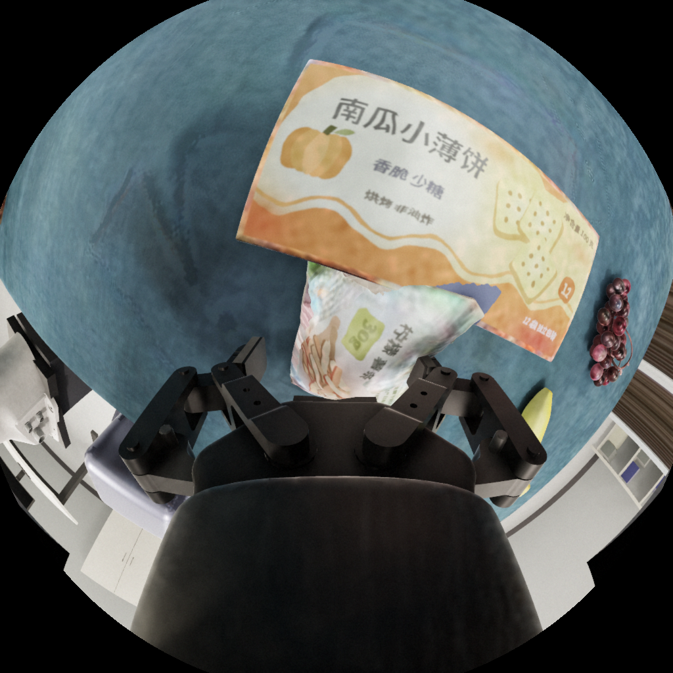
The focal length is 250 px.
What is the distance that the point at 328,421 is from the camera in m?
0.076

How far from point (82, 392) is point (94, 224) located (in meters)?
0.375

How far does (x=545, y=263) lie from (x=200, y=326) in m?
0.223

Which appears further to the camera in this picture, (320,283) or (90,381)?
(90,381)

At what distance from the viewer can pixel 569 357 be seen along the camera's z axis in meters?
0.176

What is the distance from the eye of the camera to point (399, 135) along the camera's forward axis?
7.8 centimetres

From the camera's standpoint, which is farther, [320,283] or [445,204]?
[320,283]

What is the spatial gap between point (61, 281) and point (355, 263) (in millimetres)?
301

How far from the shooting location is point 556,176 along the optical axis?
0.113 meters

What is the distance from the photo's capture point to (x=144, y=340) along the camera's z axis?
16.4cm

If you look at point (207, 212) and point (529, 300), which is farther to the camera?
point (207, 212)

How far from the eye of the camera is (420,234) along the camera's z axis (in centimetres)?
9.5

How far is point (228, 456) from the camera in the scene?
0.059 meters

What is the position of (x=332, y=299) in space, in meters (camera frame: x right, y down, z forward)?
(-0.002, -0.019, 0.129)

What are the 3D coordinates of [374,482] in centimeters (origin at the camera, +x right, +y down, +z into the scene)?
(0.5, 1.9, 2.8)

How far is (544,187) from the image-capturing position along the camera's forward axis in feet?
0.266

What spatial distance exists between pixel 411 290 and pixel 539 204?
0.294 feet
